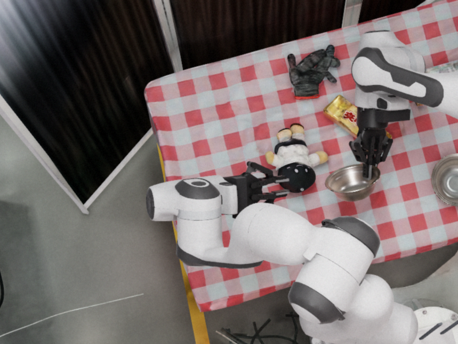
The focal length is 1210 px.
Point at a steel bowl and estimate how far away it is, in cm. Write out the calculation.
Position in the image: (344, 178)
Edges: (328, 189), (380, 176)
Size in pixels = √((380 − 328)² + (189 − 176)²) = 54 px
Physical size ≈ 12.4 cm
Depth = focal length × physical size / size in pixels = 1210 × 12.4 / 54 = 277.9 cm
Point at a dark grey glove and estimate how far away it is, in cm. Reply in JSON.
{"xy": [303, 88], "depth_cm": 306.1}
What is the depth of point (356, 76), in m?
2.70
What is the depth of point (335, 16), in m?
3.35
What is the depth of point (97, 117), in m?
3.18
